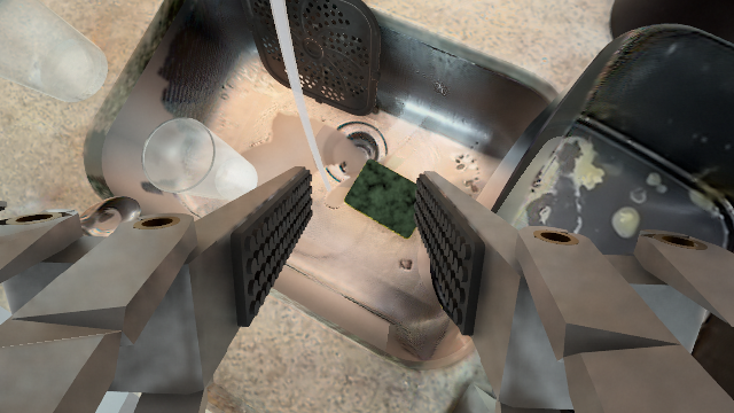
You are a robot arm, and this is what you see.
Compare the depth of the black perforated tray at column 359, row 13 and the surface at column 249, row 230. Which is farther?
the black perforated tray at column 359, row 13
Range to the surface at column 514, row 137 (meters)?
approximately 0.405 m
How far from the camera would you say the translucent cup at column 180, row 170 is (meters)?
approximately 0.414 m
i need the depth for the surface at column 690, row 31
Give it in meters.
approximately 0.181 m
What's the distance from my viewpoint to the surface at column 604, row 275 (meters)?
approximately 0.037 m
